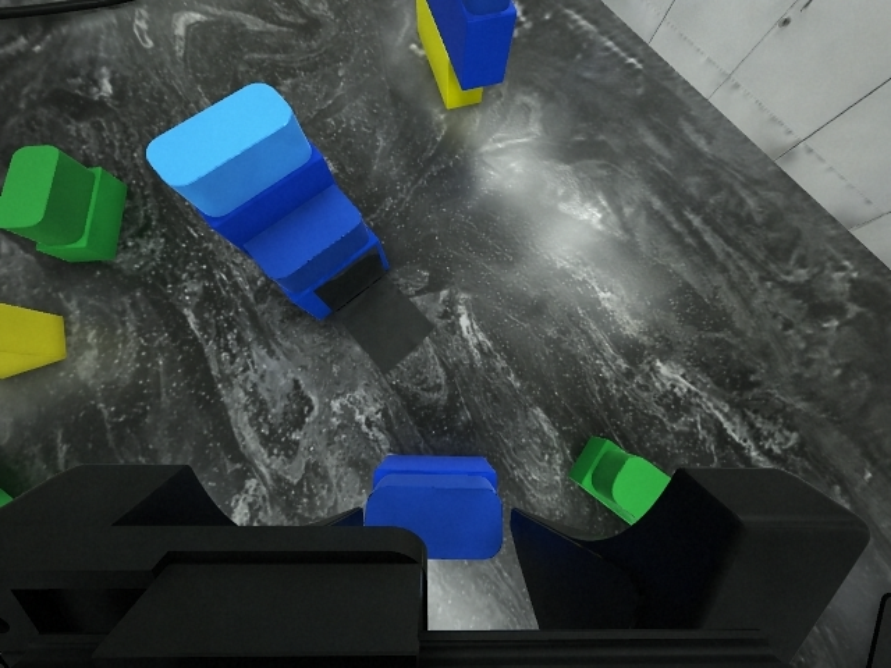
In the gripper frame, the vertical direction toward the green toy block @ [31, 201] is up.
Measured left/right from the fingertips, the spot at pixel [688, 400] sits 0.172m right.
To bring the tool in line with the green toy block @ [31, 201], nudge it left.
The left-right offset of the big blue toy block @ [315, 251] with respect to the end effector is 0.064m left.
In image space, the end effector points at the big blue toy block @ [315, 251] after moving up.
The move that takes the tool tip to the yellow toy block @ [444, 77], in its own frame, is 0.006m right, 0.256m up and 0.172m forward.
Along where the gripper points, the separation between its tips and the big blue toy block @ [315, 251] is 0.050m.
